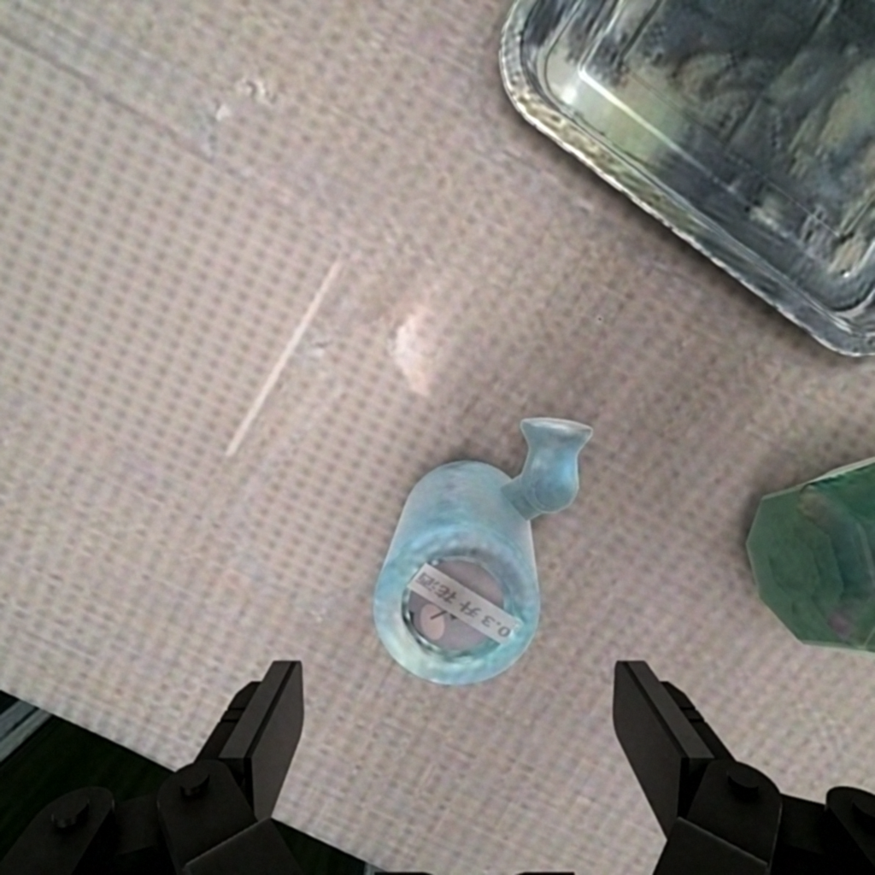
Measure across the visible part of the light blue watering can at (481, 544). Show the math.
Actual span: about 6.2 cm
Endpoints: (399, 520), (534, 560)
Span in pixels = sqrt((534 - 399)^2 + (560 - 520)^2) = 141 px
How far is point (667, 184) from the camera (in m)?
0.259
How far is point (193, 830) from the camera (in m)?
0.083
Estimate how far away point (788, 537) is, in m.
0.238
